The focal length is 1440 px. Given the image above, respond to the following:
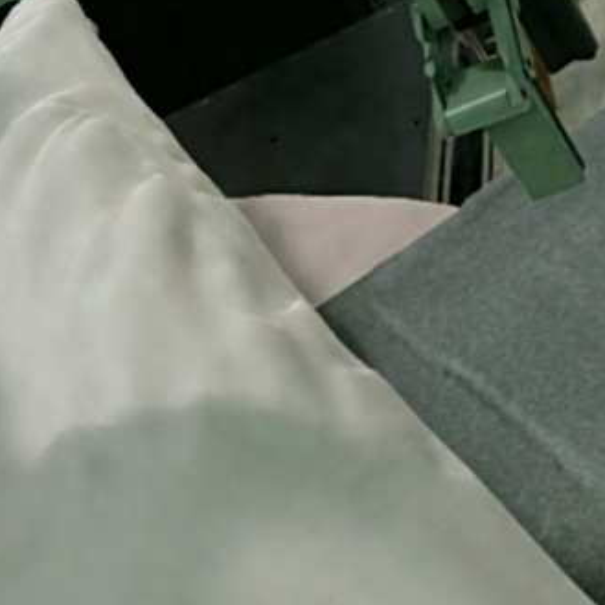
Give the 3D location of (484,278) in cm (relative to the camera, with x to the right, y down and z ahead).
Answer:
(8.8, -1.2, 69.2)

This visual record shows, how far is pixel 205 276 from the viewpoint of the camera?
602 mm

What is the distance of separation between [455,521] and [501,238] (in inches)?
9.49

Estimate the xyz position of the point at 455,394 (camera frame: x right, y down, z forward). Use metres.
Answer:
(0.069, 0.041, 0.645)

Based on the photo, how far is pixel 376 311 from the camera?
741 mm

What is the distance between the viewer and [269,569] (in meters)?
0.47

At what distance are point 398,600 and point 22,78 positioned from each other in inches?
16.70

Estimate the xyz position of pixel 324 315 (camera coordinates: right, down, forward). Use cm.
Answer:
(1.2, 0.7, 78.6)

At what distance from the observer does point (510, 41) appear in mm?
500

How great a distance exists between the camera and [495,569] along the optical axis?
0.49m

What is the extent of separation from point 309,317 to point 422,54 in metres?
0.78

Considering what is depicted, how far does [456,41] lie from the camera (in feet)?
4.63

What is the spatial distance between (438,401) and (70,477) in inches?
7.76

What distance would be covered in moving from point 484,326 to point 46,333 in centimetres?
20.3

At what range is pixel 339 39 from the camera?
1.48 metres

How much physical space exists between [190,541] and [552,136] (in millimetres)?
197

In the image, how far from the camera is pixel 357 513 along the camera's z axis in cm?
48.3

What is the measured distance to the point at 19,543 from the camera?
0.51 m
